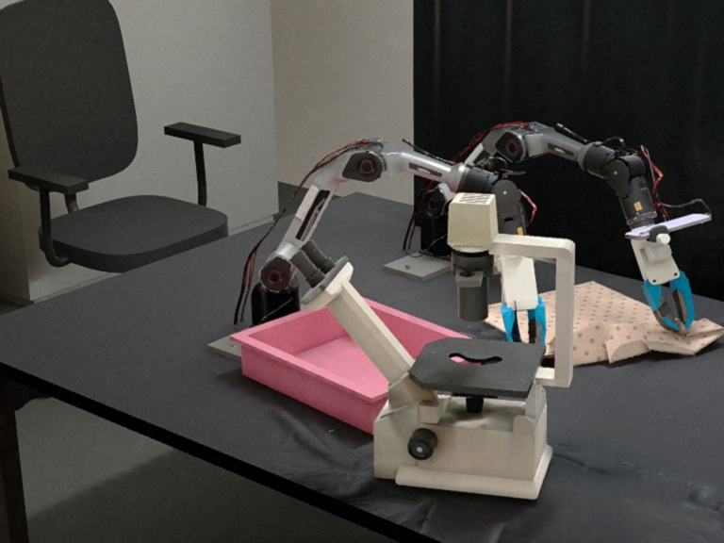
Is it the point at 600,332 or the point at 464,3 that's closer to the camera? point at 600,332
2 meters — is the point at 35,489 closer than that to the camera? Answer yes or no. No
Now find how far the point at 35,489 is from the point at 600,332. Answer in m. 1.76
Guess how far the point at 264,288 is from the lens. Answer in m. 2.88
